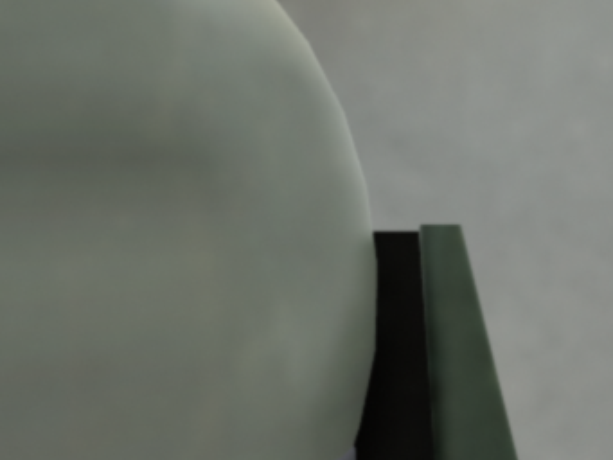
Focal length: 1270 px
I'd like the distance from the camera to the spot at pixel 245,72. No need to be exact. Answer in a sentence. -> Its depth is about 4 in.
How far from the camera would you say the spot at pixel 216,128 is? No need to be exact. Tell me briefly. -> Somewhere near 4 in.
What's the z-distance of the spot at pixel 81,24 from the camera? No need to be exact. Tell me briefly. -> 3 in or so.
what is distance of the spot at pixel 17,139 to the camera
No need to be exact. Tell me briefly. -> Estimated at 3 in.
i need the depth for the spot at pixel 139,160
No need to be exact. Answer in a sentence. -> The camera is 3 in from the spot at pixel 139,160.
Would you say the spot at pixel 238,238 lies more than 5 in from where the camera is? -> no
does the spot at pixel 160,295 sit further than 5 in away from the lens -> no
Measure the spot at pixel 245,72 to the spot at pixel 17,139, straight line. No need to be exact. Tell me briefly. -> About 1 in, straight-line.
